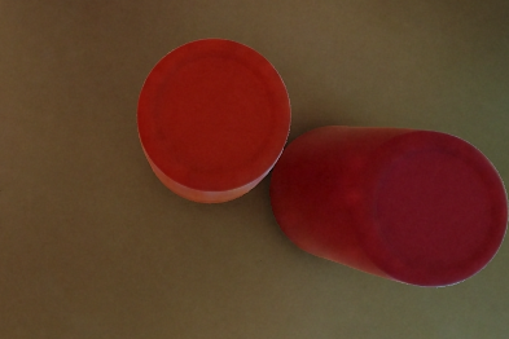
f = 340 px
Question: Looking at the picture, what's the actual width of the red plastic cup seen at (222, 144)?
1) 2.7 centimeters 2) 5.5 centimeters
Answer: 2

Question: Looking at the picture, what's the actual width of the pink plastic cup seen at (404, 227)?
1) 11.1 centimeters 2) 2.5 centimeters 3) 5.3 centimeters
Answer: 3

